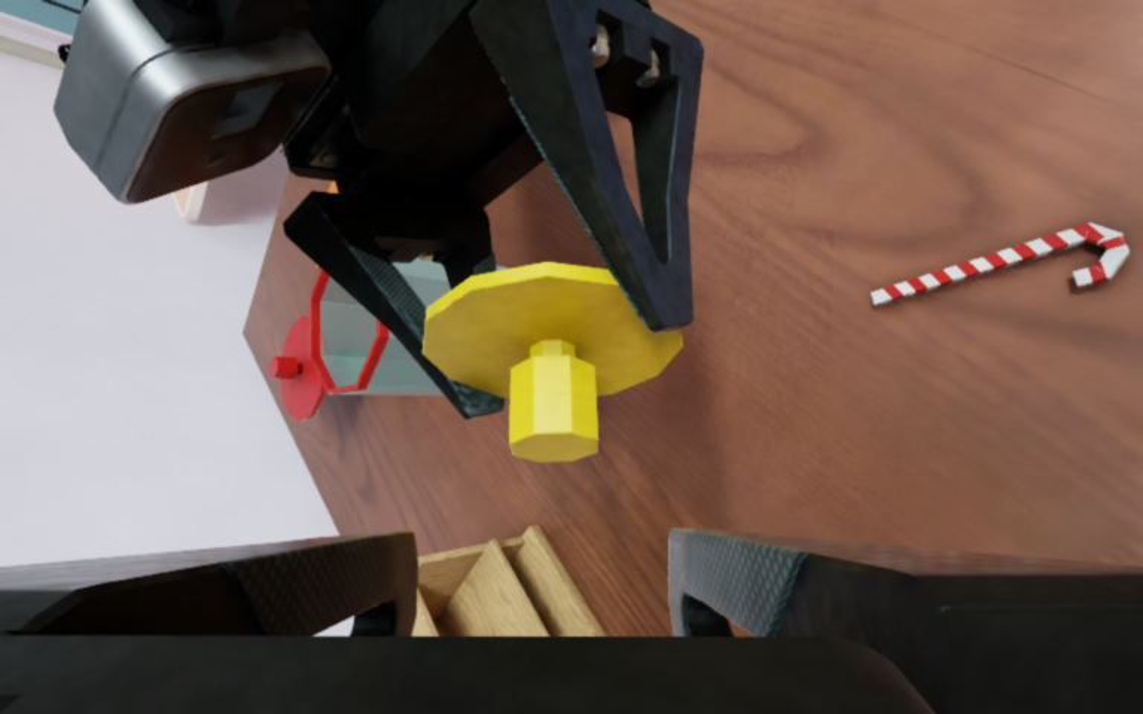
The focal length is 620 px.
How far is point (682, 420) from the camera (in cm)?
40.1
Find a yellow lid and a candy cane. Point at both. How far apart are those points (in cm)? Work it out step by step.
Yellow lid: pixel (546, 368), depth ≈ 15.6 cm
Candy cane: pixel (999, 258), depth ≈ 28.0 cm
Offset in the image plane ≈ 20.4 cm
Depth offset = 28.0 − 15.6 = 12.4 cm
Distance = √(offset in the image plane² + depth offset²) = √(20.4² + 12.4²) = 23.9 cm
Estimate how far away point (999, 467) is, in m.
0.282
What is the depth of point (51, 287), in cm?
87.9
